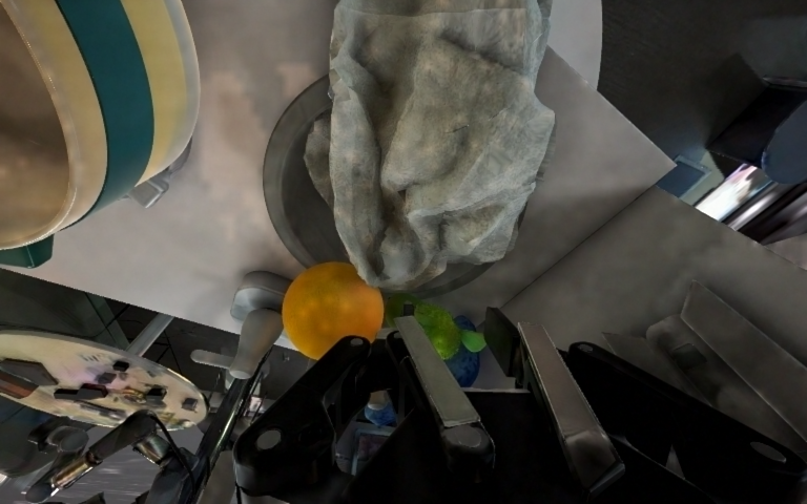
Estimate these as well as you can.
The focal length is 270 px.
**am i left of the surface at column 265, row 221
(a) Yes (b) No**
(b)

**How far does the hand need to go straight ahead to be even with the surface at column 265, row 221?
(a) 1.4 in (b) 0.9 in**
(b)

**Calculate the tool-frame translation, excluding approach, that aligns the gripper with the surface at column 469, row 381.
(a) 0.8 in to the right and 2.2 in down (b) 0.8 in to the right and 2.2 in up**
(a)

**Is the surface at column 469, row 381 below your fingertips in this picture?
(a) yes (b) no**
(a)

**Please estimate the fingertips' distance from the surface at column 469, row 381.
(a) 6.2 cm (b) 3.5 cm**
(a)

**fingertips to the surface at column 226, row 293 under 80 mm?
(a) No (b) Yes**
(a)

